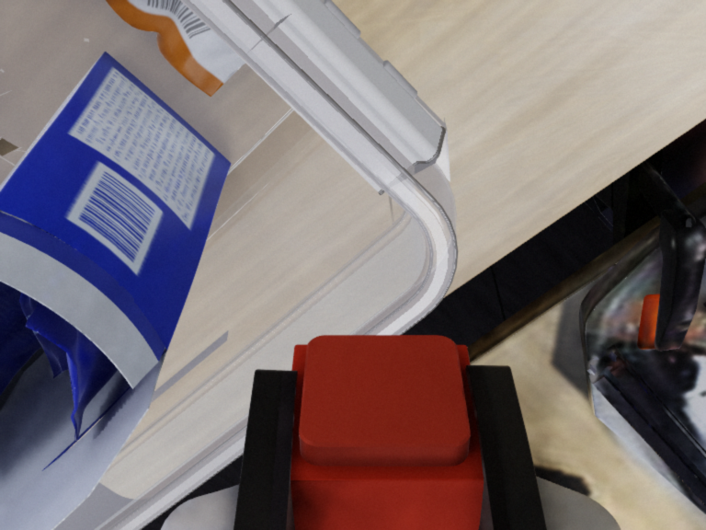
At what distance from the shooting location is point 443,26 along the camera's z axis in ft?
1.066

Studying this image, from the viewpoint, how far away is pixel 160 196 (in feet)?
0.924

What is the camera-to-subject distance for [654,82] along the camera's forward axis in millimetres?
336

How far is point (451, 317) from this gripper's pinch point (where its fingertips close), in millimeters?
1334

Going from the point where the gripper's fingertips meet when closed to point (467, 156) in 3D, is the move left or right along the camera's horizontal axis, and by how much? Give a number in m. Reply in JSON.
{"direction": "right", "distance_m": 0.048}

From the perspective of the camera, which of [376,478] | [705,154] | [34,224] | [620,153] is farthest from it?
[705,154]

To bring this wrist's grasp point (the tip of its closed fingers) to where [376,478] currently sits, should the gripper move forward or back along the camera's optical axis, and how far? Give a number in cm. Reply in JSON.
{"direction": "back", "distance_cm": 2.6}

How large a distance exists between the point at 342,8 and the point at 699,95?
16.0 centimetres

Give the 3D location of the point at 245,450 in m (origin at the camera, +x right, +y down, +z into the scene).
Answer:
(-0.017, 0.029, 0.120)

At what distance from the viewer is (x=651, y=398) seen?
0.477 metres

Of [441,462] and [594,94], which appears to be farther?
[594,94]

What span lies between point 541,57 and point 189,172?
0.157 metres

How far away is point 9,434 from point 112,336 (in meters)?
0.170

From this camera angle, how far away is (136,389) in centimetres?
24.3

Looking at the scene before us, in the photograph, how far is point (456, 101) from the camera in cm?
34.2

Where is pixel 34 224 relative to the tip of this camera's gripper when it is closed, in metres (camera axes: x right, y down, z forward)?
(-0.096, -0.038, 0.078)

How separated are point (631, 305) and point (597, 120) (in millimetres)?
160

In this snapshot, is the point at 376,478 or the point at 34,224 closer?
the point at 376,478

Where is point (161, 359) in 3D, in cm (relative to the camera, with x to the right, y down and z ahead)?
(-6.0, 3.0, 24.3)

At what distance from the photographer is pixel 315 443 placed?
117 millimetres

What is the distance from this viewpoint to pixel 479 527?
4.81 inches

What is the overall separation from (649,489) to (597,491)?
0.121ft

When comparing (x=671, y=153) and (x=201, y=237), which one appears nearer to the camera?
(x=201, y=237)

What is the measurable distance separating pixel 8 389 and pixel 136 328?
220mm

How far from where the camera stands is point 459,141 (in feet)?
1.156

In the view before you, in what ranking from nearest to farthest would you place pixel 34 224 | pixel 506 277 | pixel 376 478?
1. pixel 376 478
2. pixel 34 224
3. pixel 506 277

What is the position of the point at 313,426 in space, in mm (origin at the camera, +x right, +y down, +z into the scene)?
(-6, 25, 120)
